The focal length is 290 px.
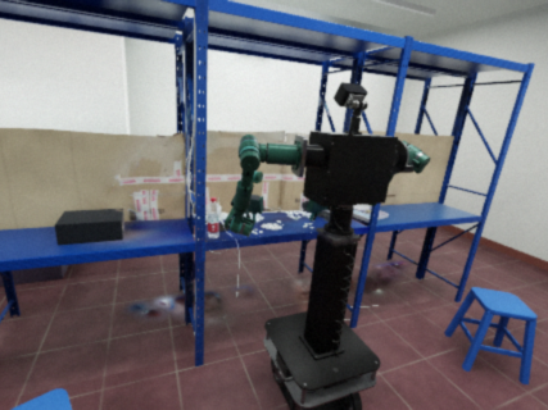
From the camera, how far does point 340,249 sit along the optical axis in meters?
1.299

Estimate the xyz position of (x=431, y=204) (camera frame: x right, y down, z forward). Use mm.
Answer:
(1438, -4, 2751)

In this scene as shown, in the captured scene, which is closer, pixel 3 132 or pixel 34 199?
pixel 3 132

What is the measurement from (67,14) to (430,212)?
111.15 inches

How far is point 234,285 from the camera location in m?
2.676

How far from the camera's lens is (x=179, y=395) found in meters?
1.592

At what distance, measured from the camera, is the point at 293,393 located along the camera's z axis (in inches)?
53.65

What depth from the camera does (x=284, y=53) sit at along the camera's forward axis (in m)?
2.176

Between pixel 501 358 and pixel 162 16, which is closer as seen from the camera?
pixel 162 16

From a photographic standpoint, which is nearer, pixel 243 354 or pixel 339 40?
pixel 339 40

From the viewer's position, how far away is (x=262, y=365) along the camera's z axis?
1843 mm

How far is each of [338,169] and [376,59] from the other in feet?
4.510

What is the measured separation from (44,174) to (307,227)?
1.518 m

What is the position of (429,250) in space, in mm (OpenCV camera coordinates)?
(1560, 461, 3032)

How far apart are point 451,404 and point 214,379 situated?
1.366 m

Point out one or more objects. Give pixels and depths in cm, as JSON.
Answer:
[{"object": "clear water bottle", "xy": [213, 212], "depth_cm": 156.6}, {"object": "black rectangular block", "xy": [84, 224], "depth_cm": 139.8}]

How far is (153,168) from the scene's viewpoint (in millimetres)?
1685

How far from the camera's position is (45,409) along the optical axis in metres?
1.003
